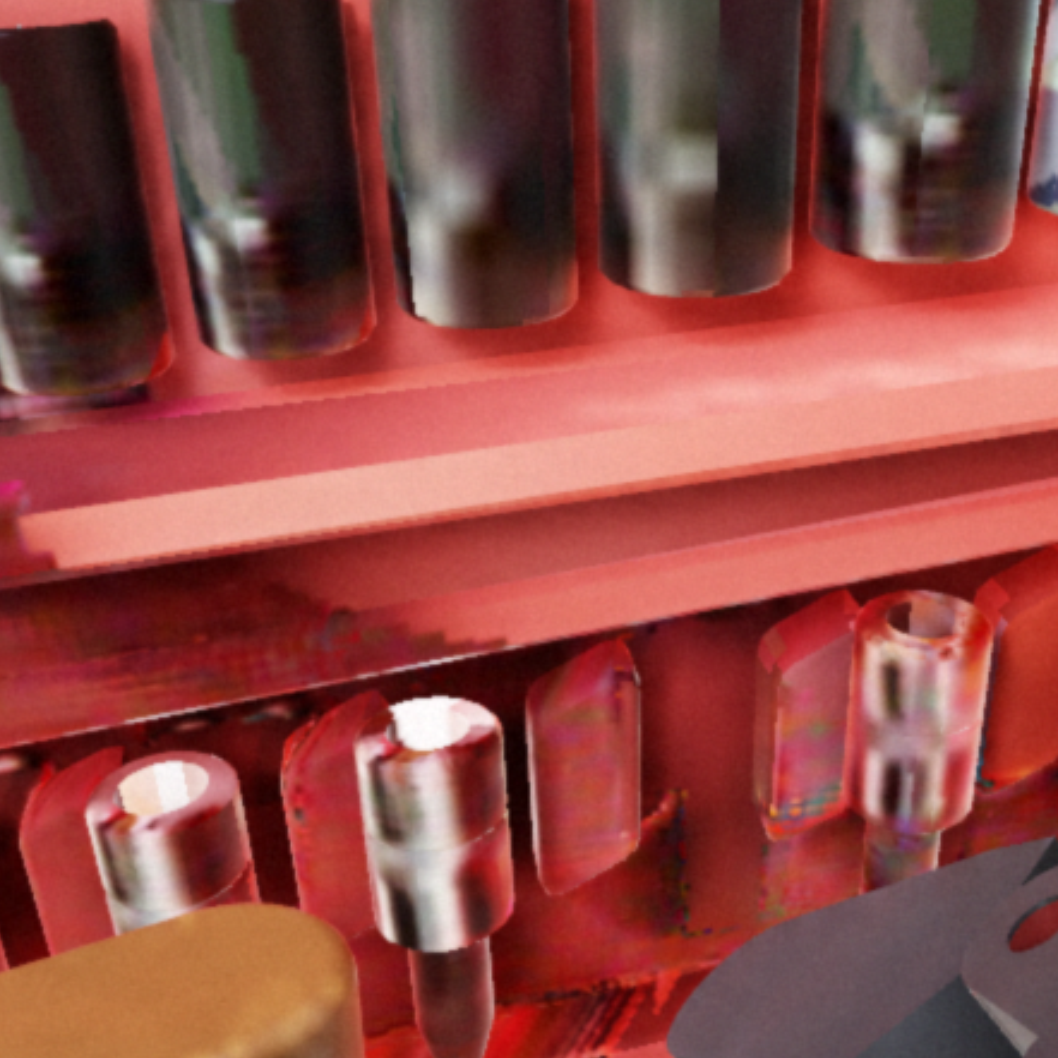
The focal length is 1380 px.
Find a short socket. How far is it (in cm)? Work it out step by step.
Pixel: (279, 250)
Endpoints: (173, 178), (359, 158)
Span in the image = √((359 − 173)² + (178 − 158)²) = 187 px
Actual span ≈ 1.2 cm
Depth = focal length × actual span ÷ span in the image = 1380 × 1.2 ÷ 187 = 8.9 cm
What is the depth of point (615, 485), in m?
0.094
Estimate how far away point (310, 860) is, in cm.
11.8
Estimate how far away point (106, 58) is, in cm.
8.4
